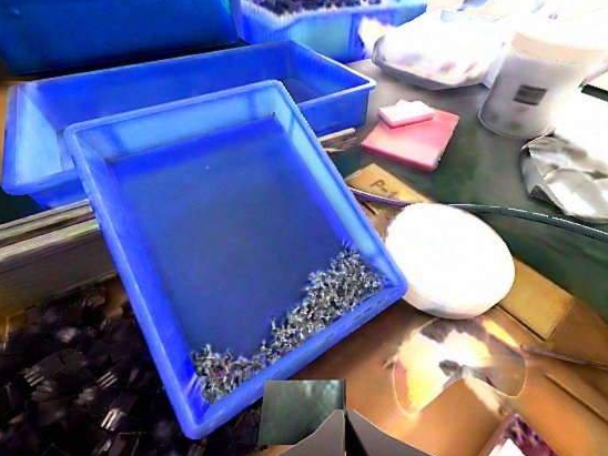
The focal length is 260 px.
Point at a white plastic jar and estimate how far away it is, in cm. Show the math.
Position in the image: (547, 88)
Edge pixels: (497, 74), (563, 105)
Size in pixels = √((563 − 497)² + (105 − 74)²) = 73 px
True size ≈ 9.7 cm
Distance = focal length × true size ÷ size in pixels = 260 × 9.7 ÷ 73 = 34.5 cm
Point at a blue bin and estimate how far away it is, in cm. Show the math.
Position in the image: (206, 218)
Edge pixels: (190, 97), (300, 369)
Size in pixels = √((300 − 190)² + (369 − 97)²) = 293 px
True size ≈ 21.5 cm
Distance = focal length × true size ÷ size in pixels = 260 × 21.5 ÷ 293 = 19.1 cm
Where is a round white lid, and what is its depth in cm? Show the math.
Position in the image: (460, 254)
Edge pixels: (431, 203), (470, 317)
Size in pixels = √((470 − 431)² + (317 − 203)²) = 120 px
True size ≈ 10.8 cm
Distance = focal length × true size ÷ size in pixels = 260 × 10.8 ÷ 120 = 23.4 cm
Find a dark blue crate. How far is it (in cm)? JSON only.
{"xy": [143, 7], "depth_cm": 50.1}
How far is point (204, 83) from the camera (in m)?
0.419
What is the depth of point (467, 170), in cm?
33.6
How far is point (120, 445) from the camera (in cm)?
13.2
